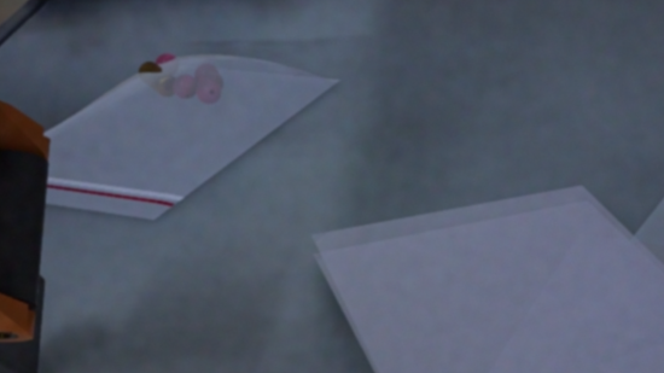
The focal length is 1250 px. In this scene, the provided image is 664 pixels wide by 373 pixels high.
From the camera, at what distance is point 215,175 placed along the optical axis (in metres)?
0.346

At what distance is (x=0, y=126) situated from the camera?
0.602ft

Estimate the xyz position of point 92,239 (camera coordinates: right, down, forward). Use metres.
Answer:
(-0.059, 0.013, 0.316)

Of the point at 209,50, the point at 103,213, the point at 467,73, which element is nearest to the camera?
the point at 103,213

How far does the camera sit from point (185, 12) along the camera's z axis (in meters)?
0.497

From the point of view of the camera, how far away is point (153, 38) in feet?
1.539

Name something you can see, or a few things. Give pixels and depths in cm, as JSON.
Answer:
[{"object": "filled zip bag", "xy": [205, 106], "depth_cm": 37.7}, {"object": "empty zip bag", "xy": [560, 308], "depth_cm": 25.2}]

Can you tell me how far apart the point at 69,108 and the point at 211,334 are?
0.525ft

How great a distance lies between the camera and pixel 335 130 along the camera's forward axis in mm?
369

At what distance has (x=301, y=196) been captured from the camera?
32.9 cm

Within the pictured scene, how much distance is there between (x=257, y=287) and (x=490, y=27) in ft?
0.648

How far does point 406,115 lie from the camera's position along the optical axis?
377mm

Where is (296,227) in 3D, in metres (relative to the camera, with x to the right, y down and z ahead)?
(-0.009, 0.010, 0.312)

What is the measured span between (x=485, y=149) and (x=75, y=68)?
16.6cm

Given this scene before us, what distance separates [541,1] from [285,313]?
241mm

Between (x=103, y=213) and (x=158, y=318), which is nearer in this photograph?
(x=158, y=318)

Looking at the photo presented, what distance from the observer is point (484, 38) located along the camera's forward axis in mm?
439

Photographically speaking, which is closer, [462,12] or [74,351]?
[74,351]
